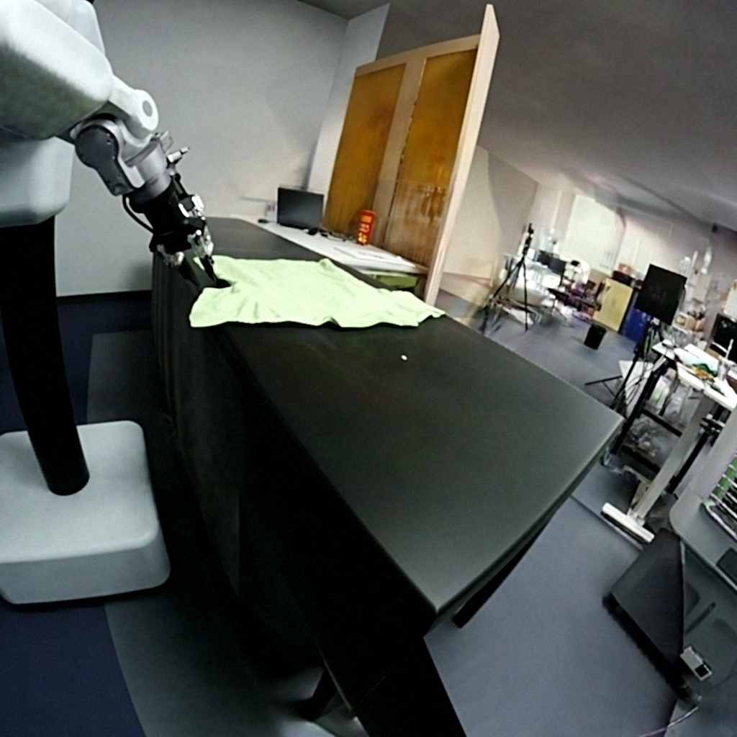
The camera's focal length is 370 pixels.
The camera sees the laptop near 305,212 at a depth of 222 centimetres.
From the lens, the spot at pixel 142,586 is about 68 centimetres away.
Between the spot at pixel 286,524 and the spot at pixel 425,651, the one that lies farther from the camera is the spot at pixel 286,524.
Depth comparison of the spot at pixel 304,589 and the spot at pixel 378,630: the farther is the spot at pixel 304,589.
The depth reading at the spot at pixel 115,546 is 60 centimetres.
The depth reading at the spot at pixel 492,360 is 70 centimetres.
